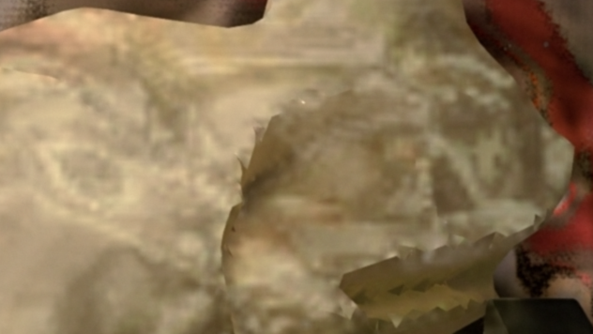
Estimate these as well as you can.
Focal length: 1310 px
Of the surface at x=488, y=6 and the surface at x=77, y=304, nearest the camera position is the surface at x=77, y=304.
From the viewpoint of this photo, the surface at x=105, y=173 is 9.9cm away.
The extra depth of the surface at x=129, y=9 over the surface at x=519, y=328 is 10.0cm.
